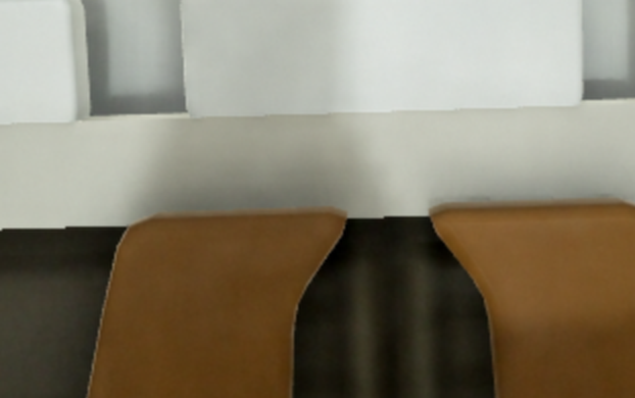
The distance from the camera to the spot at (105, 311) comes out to 15 cm.
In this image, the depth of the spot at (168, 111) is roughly 18 cm.
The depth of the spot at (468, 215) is 14 cm.
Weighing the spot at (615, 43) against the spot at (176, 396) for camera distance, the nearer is the spot at (176, 396).
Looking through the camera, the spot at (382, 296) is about 15 cm away.
